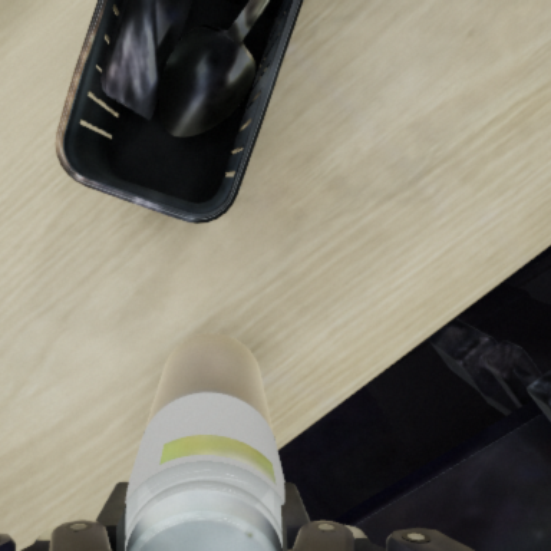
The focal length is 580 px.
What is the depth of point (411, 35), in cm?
29.1
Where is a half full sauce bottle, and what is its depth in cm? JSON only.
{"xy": [204, 385], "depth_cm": 20.7}
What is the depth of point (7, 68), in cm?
29.4
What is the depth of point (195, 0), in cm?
25.8
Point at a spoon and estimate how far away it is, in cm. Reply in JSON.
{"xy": [227, 72], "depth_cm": 24.5}
